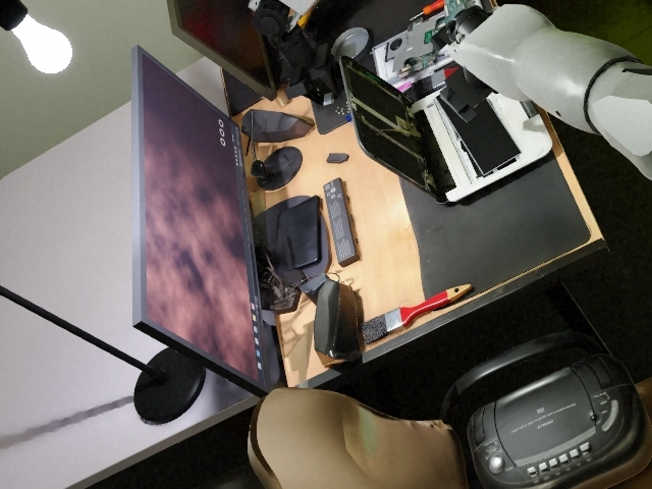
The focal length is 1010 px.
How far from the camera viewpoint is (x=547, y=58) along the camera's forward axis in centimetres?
120.4

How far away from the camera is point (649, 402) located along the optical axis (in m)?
1.619

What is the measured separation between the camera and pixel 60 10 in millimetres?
2857

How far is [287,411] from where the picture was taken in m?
1.433

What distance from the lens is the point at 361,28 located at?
208.8 cm

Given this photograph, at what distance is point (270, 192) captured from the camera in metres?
1.990

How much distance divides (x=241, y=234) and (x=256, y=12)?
0.430m

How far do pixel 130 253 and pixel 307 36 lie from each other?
606 mm

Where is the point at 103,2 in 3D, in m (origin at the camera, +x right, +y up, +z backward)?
(-0.631, 0.686, -2.865)

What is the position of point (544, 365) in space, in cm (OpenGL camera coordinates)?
(49.5, -27.4, -229.1)

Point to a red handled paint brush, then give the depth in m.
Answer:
(378, 327), 1.630 m

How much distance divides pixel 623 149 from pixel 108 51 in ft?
7.150

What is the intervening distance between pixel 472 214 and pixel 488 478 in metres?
0.429

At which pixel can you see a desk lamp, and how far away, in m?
[185,379], 1.853 m

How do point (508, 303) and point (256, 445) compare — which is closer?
point (256, 445)

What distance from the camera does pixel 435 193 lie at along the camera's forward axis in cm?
170.7

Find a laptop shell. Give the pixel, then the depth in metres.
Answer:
(389, 124), 1.750 metres

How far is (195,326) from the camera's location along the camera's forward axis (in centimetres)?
150.6

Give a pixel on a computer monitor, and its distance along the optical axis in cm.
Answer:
[207,203], 173.7 cm

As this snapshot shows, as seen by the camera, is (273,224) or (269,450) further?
(273,224)

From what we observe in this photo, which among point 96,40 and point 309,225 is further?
point 96,40
